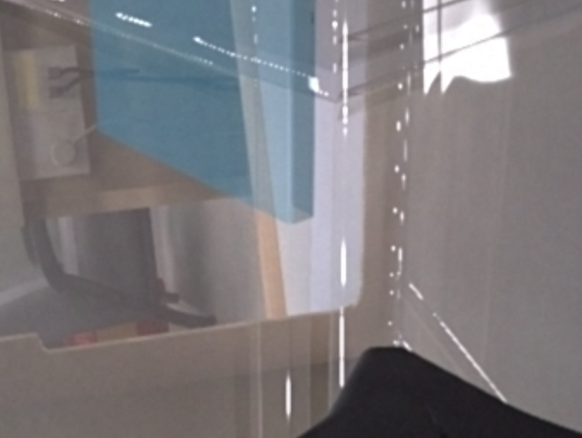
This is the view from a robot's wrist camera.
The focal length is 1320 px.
> So how far away from us is the surface at (374, 435) in this picture, in cm?
~8.6 centimeters
> Distance of the surface at (464, 421) from the lens, in cm?
~9.0 centimeters
> Estimate the camera's range to the surface at (395, 414). [cm]
~9.3 centimeters
